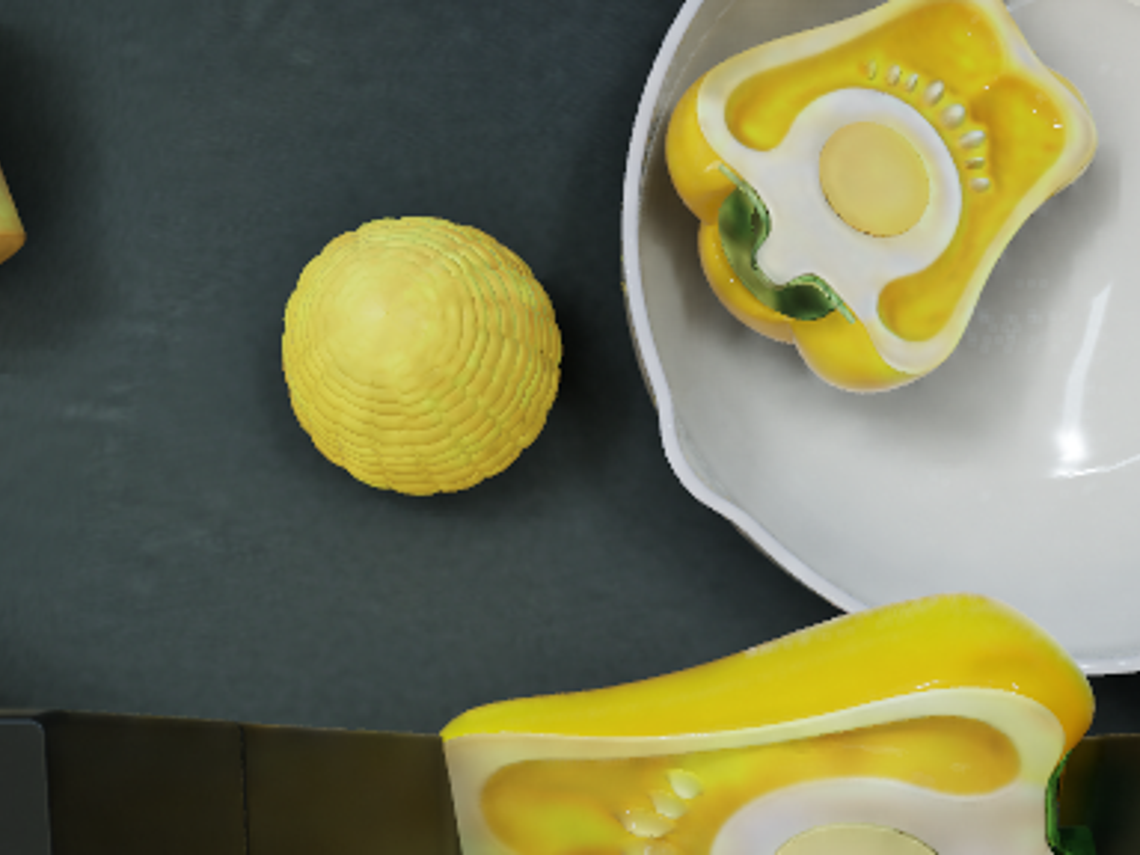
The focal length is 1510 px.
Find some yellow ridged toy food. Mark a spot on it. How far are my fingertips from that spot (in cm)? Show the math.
Where the fingertips would meet: at (790, 780), depth ≈ 14.2 cm
Yellow ridged toy food: at (405, 304), depth ≈ 18.2 cm
Forward = object depth − fingertip depth = 18.2 − 14.2 = 4.0 cm
Right of the fingertips ≈ -4.5 cm
Down from the fingertips ≈ -4.8 cm
Straight-line distance = √(forward² + right² + down²) = √(4.0² + (-4.5)² + (-4.8)²) = 7.7 cm
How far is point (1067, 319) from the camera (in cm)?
22.4
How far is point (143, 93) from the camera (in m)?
0.22
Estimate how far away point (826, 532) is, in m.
0.21
